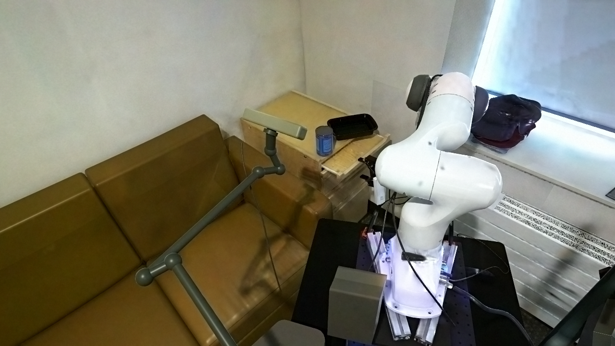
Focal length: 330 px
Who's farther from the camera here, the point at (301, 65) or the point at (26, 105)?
As for the point at (301, 65) and the point at (26, 105), the farther away is the point at (301, 65).
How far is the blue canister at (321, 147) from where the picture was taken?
The z-distance from the camera to the blue canister at (321, 147) is 1.4 meters.
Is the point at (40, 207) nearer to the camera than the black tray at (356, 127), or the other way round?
From the camera's viewpoint, the closer of the black tray at (356, 127) and the point at (40, 207) is the point at (40, 207).
